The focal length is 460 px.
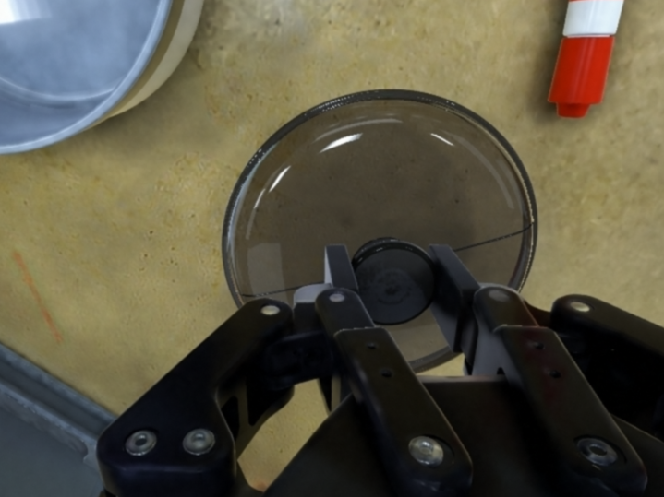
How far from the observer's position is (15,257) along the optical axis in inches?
7.99

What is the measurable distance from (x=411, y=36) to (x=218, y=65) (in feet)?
0.250

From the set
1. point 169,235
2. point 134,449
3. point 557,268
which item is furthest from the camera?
point 557,268

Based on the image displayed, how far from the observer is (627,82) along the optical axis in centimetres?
19.6

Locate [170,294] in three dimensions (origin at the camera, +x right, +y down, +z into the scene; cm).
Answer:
(-7.8, 2.2, 21.6)

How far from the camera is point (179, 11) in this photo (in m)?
0.130

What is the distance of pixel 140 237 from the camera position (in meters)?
0.204

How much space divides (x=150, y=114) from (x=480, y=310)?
0.483 feet

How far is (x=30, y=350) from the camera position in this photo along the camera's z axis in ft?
0.730

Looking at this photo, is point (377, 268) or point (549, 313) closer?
point (549, 313)

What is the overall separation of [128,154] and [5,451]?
14.8 cm

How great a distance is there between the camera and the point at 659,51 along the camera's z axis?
19.2 centimetres

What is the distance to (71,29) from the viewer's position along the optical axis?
16.6 cm

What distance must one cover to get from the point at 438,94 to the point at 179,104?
10.5cm

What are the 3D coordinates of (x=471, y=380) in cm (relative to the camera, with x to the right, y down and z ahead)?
(2.9, 2.8, 10.0)

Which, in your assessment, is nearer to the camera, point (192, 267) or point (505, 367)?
point (505, 367)

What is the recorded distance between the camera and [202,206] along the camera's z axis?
20.1 cm
